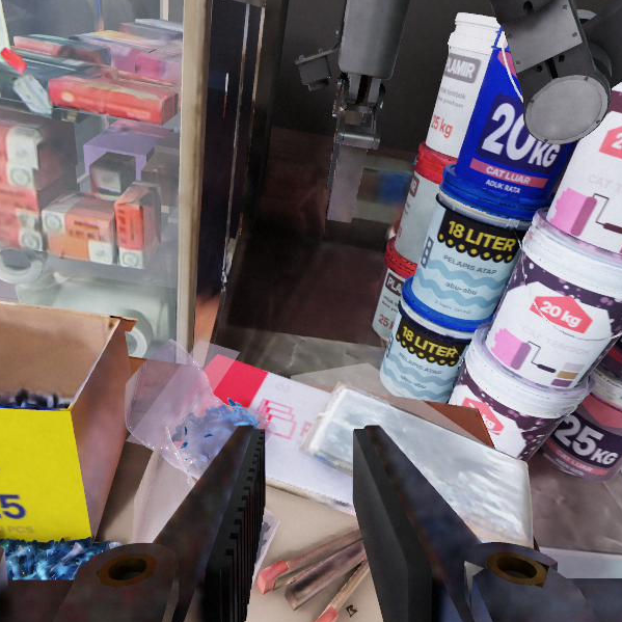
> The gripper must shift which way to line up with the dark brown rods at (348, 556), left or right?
right
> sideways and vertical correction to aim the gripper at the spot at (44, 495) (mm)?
136 millimetres left and 59 millimetres down
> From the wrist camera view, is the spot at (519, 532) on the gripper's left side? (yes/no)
no
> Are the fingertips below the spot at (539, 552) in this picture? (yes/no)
no
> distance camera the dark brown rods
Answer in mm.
278 millimetres
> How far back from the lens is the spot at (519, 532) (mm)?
307 millimetres
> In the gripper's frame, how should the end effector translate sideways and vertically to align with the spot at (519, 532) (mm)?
145 millimetres right and 114 millimetres down
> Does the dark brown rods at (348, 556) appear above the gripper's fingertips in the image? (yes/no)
no
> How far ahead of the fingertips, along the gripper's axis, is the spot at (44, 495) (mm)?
115 millimetres
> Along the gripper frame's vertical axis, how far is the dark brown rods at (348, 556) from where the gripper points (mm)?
113 millimetres down
